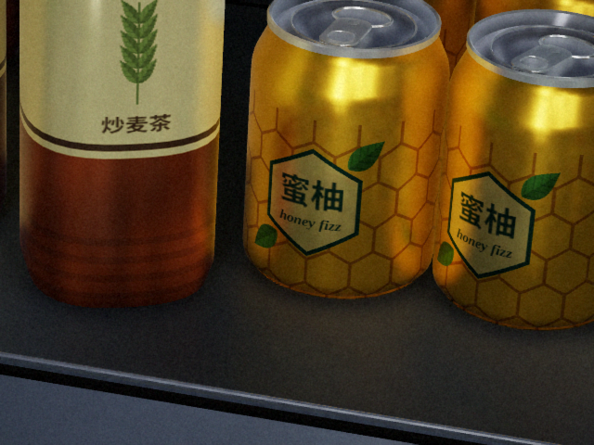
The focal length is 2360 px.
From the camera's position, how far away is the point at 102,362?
2.432 ft

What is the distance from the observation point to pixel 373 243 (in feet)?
2.540

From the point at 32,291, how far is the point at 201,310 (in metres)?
0.057

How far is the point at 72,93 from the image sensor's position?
0.733 m

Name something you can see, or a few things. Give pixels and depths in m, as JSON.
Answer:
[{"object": "bottle", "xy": [110, 181], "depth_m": 0.747}]

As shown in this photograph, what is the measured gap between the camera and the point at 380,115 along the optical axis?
0.752m

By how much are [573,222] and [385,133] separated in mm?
66

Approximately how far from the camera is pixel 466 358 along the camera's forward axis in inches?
29.76

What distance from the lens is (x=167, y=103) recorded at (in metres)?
0.739

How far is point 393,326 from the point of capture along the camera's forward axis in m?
0.771

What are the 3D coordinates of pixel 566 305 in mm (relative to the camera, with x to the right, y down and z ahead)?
(88, 27, 768)

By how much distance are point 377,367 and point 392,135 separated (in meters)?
0.075

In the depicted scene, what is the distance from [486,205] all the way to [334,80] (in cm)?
6.3

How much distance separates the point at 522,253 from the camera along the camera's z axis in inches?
29.86

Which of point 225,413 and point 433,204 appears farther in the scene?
point 433,204

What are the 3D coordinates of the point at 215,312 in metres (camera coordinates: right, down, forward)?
(-0.027, 0.030, 0.773)

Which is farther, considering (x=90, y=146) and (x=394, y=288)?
(x=394, y=288)
